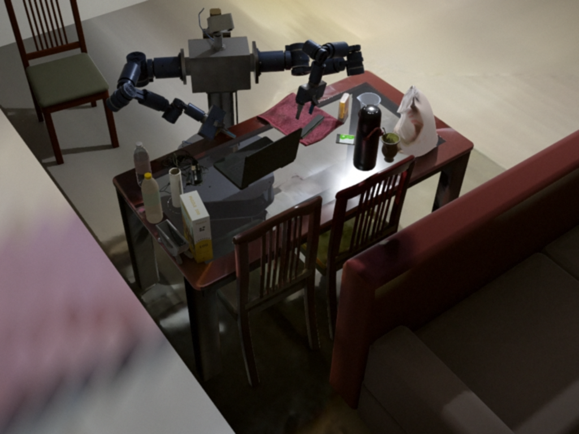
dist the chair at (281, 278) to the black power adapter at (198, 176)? The chair at (281, 278) and the black power adapter at (198, 176) sit about 65 cm from each other.
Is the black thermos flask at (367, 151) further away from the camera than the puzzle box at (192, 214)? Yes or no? yes
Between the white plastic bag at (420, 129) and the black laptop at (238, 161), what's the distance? The Euclidean distance from the white plastic bag at (420, 129) to the black laptop at (238, 161) measures 90 cm.
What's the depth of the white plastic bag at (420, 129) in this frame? The distance between the lens and the white plastic bag at (420, 129) is 347 cm.
